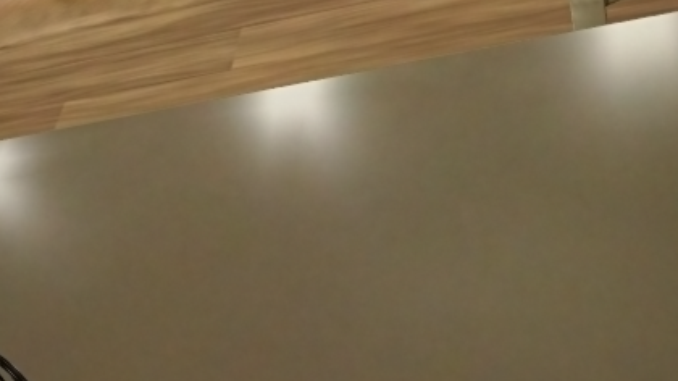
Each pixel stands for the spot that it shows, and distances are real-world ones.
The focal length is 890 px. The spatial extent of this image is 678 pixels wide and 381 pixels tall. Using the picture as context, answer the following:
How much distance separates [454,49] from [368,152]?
1.480 meters

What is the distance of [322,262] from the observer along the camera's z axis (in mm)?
394

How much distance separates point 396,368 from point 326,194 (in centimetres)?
10.3

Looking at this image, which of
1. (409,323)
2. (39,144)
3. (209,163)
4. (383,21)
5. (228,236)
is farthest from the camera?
(383,21)

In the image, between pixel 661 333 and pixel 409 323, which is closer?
pixel 661 333

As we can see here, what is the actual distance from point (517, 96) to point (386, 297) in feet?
0.403

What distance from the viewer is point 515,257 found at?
14.41 inches

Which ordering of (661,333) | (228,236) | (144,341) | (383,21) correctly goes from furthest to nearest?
1. (383,21)
2. (228,236)
3. (144,341)
4. (661,333)

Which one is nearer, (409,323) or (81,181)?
(409,323)

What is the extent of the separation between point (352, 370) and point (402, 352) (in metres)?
0.021

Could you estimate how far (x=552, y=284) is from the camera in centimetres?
35.3

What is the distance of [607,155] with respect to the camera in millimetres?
387

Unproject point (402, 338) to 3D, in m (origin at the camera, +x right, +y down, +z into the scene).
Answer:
(0.025, 0.059, 0.356)

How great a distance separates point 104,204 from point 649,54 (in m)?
0.280

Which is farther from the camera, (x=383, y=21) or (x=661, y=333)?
(x=383, y=21)

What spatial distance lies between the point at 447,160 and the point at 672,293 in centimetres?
11.7

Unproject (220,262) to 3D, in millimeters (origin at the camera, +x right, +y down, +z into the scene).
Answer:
(-56, 34, 411)

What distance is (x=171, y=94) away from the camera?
206.1 cm

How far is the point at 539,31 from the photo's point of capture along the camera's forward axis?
182.4 centimetres

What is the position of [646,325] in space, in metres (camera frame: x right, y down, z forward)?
(0.111, 0.049, 0.330)

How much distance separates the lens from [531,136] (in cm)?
40.6

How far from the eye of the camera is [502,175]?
1.300ft

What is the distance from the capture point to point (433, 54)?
6.156 ft
